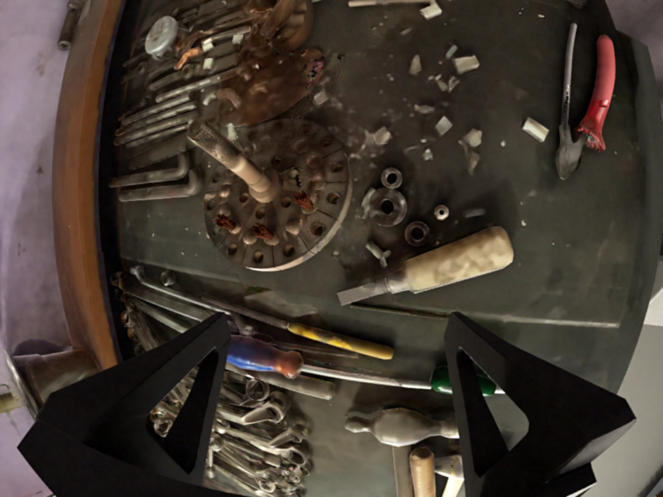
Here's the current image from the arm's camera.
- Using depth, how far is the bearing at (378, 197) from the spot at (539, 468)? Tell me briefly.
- The estimated distance from the spot at (539, 468) to the bearing at (378, 197) is 20.9cm.
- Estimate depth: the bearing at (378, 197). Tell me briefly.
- In camera coordinates, the bearing at (378, 197) has a depth of 23.3cm.
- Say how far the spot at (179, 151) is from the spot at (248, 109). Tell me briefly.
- The spot at (248, 109) lies at a distance from the spot at (179, 151) of about 10.5cm.
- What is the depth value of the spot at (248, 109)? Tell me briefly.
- The distance between the lens and the spot at (248, 109) is 26.7cm.
